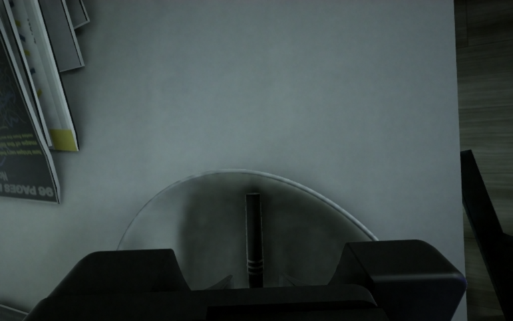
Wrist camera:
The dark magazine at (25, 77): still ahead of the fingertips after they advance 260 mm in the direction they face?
No

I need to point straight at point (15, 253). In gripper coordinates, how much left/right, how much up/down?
306 mm left, 91 mm down

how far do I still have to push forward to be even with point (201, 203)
28 mm

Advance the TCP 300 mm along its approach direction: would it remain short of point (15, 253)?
No

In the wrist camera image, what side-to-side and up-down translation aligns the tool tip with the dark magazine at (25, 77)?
231 mm left, 121 mm up

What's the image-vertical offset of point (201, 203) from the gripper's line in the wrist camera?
42 mm up

